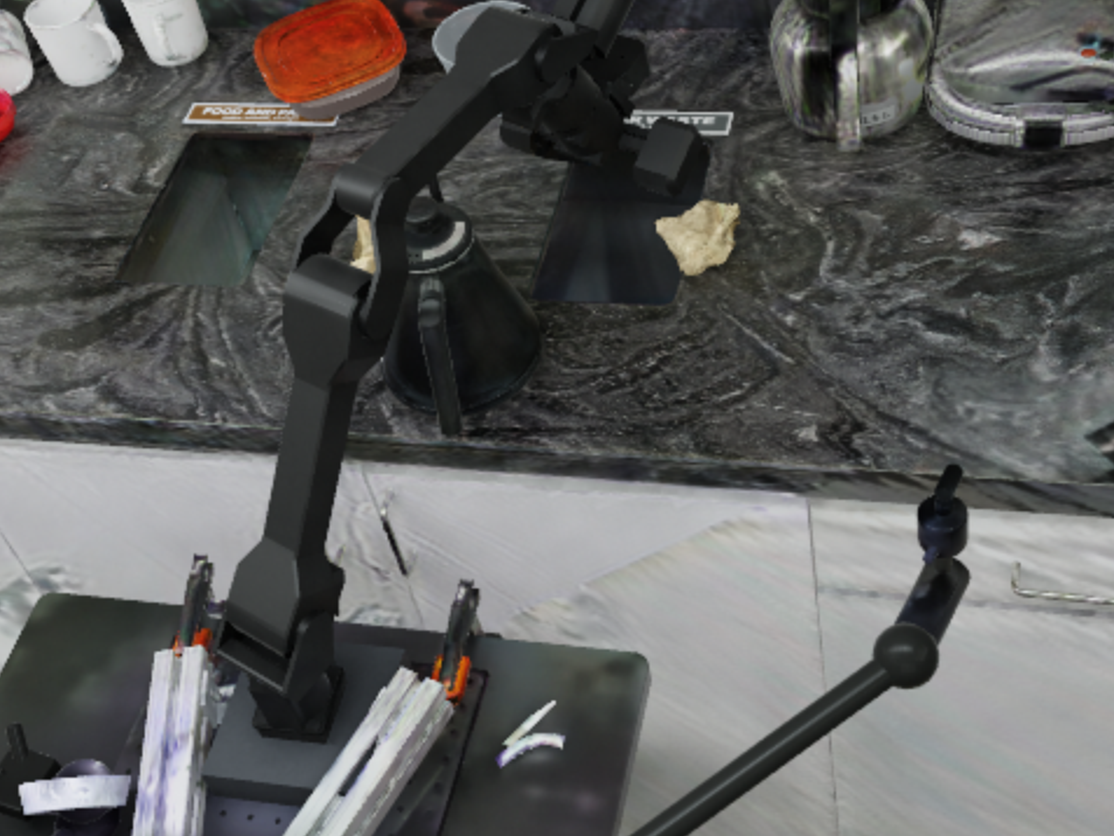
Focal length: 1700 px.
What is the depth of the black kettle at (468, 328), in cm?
158.4
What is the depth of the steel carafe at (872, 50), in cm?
164.6
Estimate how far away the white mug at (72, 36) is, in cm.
189.7
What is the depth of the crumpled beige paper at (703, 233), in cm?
163.2
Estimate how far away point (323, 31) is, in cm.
188.9
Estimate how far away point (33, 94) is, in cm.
198.3
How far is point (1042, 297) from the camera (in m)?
1.529
